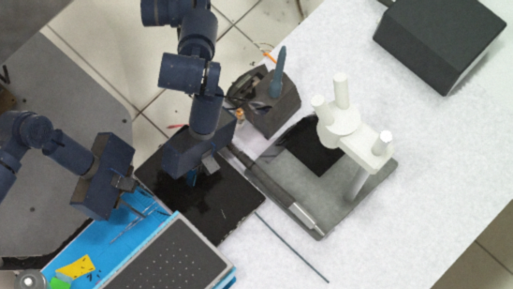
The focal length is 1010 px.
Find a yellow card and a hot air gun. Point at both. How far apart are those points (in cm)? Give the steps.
Yellow card: at (79, 269), depth: about 209.1 cm
Hot air gun: at (306, 219), depth: about 209.4 cm
Difference across the image: about 48.2 cm
Depth difference = 209.4 - 209.1 = 0.3 cm
Total distance = sqrt(difference across the image^2 + depth difference^2) = sqrt(48.2^2 + 0.3^2) = 48.2 cm
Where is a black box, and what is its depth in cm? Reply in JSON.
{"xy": [457, 42], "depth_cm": 213.9}
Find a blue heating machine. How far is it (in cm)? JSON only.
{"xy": [186, 264], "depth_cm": 198.3}
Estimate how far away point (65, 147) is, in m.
1.907
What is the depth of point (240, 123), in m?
2.170
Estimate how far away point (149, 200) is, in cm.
214.4
